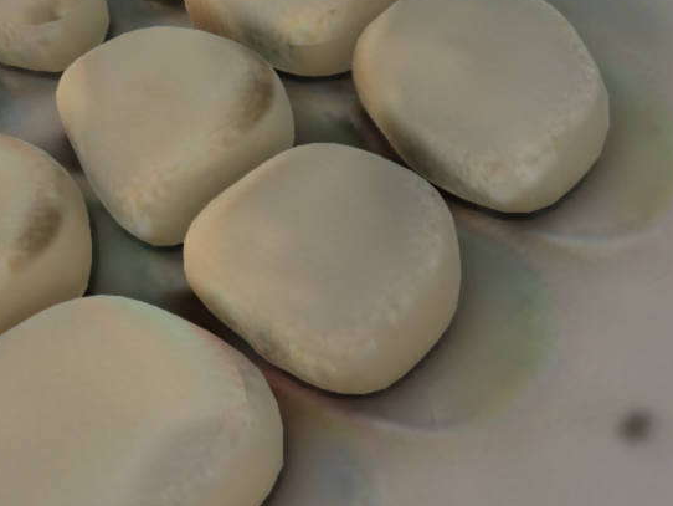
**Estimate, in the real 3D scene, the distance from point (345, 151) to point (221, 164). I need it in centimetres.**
~2.5 cm.

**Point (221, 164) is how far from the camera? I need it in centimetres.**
~17.9 cm.

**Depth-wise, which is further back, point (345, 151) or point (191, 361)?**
Point (345, 151).

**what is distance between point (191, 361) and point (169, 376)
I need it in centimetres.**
~0.4 cm.

